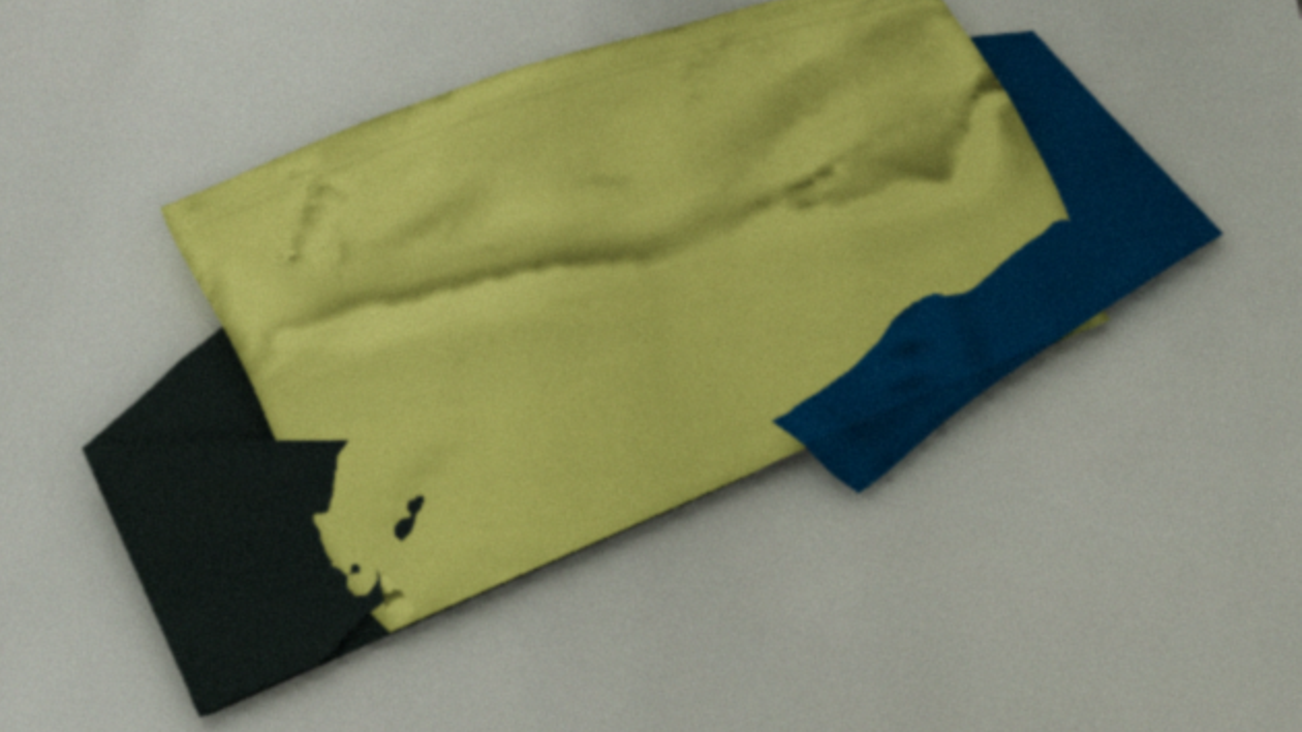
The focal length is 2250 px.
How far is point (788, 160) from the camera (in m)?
0.983
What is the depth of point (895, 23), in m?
1.043
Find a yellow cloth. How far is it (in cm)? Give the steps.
Position in the image: (505, 354)
Opposite edges: (97, 481), (1126, 130)
Apparent size = sqrt((1126 - 97)^2 + (481 - 130)^2) = 1087 px
Real size: about 47.5 cm
Distance = focal length * real size / apparent size = 2250 * 47.5 / 1087 = 98.3 cm
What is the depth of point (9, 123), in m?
1.023
